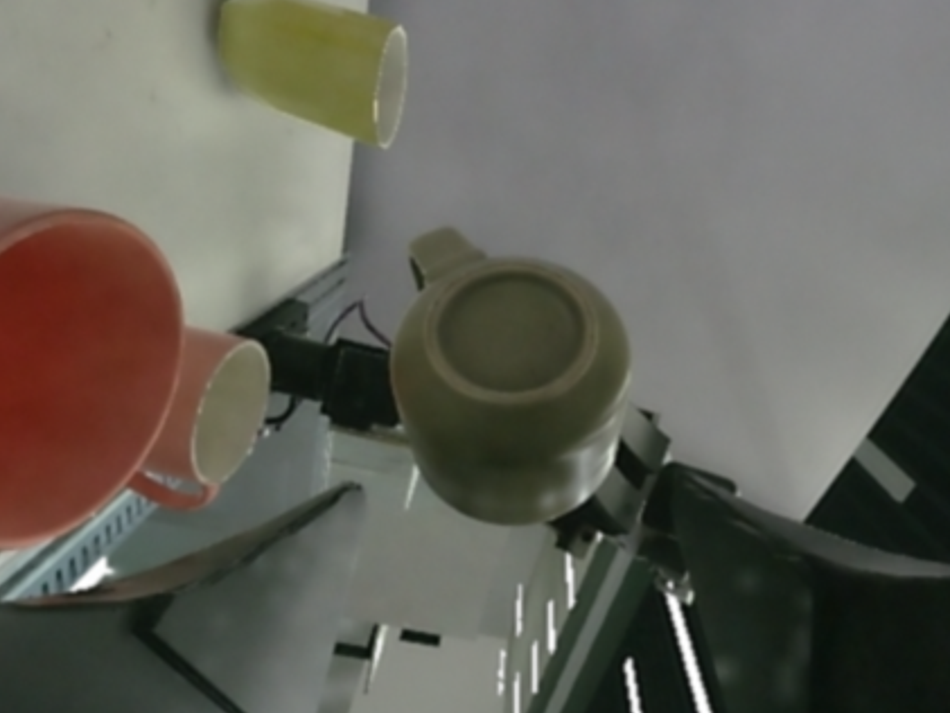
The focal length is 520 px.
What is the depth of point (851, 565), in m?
0.079
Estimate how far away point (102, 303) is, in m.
0.168
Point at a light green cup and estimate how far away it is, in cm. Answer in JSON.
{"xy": [350, 91], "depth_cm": 36.4}
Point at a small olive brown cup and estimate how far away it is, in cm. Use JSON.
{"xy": [502, 452], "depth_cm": 11.6}
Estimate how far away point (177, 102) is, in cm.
34.0
